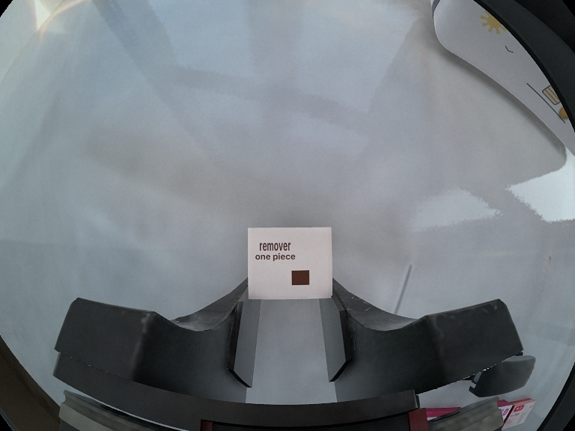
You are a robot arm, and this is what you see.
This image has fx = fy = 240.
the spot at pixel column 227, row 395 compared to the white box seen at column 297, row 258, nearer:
spot at pixel column 227, row 395
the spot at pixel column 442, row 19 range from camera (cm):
15
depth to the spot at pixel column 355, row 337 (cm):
7
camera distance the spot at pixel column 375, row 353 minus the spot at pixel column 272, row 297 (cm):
-5
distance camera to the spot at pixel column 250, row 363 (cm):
10
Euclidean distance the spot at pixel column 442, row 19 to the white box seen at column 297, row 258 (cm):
27
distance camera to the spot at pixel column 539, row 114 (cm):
17
